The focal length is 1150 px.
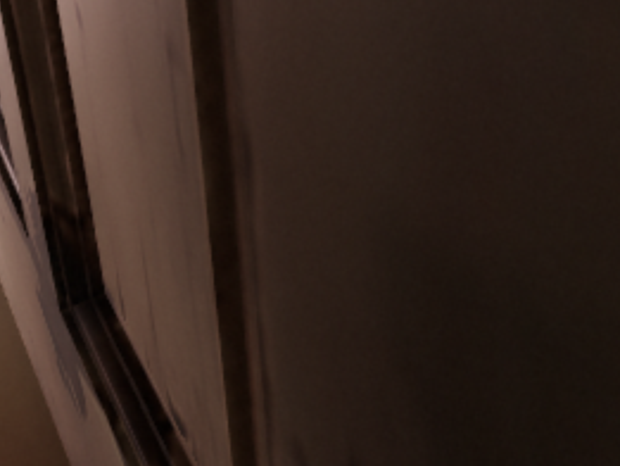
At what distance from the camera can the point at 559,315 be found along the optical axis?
85 millimetres

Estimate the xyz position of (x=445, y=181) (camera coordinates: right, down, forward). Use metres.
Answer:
(0.011, -0.004, 0.095)

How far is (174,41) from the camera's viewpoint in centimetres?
18.7

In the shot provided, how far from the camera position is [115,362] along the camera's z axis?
35.6 centimetres

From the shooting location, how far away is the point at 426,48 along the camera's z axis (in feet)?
0.298

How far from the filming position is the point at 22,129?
0.342 meters

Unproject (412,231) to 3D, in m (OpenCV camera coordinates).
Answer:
(0.009, 0.000, 0.105)

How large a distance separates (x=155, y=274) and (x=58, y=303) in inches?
5.22

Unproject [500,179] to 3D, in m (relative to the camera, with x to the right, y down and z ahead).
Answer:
(0.014, -0.004, 0.087)

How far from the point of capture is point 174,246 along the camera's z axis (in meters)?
0.233

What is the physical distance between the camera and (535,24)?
76mm

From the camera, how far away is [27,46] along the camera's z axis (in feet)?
1.043

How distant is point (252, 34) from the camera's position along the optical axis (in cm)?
12.8
